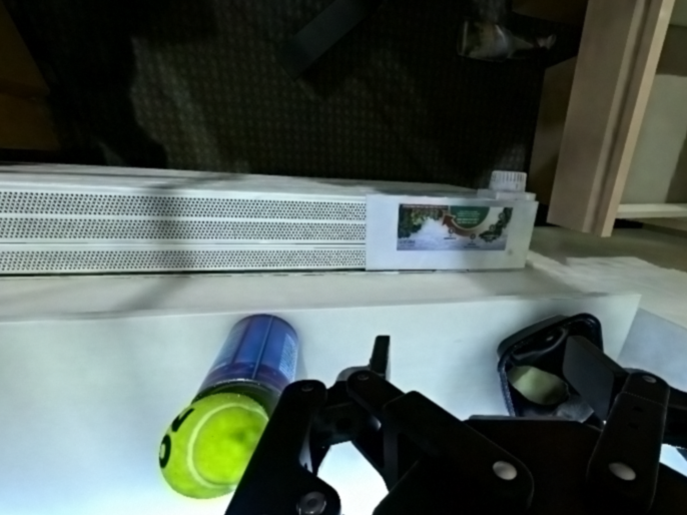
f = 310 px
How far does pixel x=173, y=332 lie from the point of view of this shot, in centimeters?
35.7 cm
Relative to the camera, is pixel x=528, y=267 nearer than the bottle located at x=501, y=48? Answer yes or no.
Yes
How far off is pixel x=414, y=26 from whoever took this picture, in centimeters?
98.4 cm
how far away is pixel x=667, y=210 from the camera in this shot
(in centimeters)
48.1 cm
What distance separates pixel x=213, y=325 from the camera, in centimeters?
35.7 cm
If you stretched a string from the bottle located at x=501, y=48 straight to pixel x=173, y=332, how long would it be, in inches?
44.3 in
